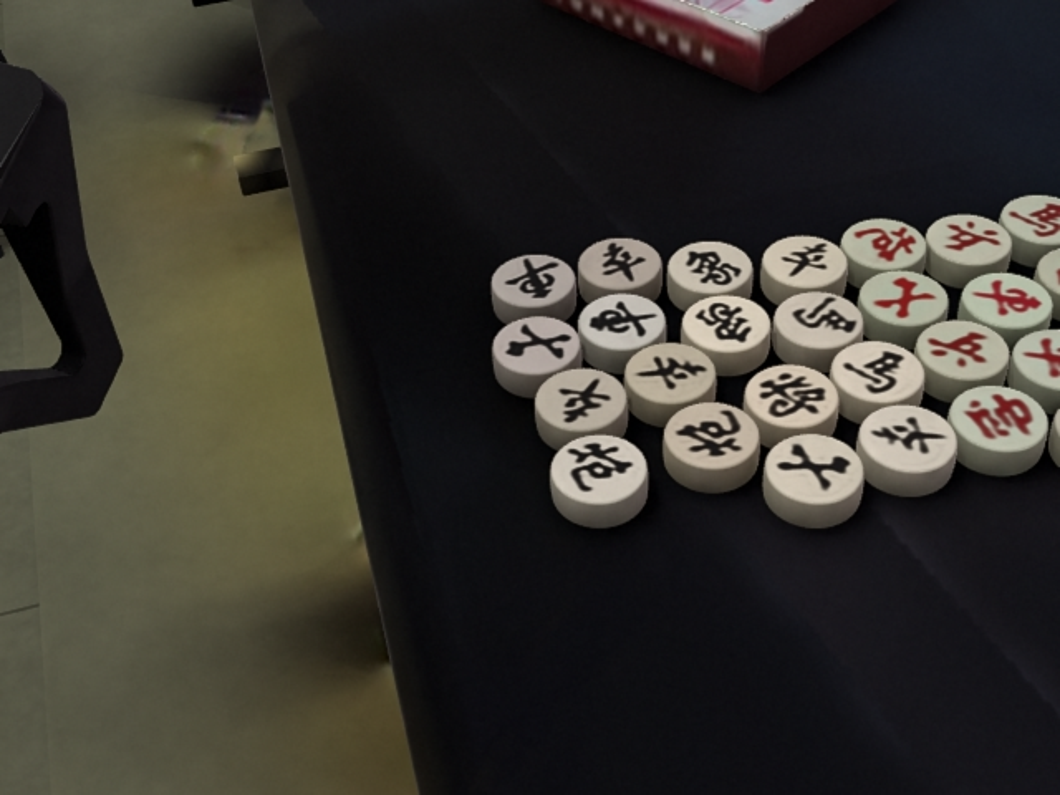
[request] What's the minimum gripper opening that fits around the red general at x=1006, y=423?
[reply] 25 mm
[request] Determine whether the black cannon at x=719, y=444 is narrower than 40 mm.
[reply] Yes
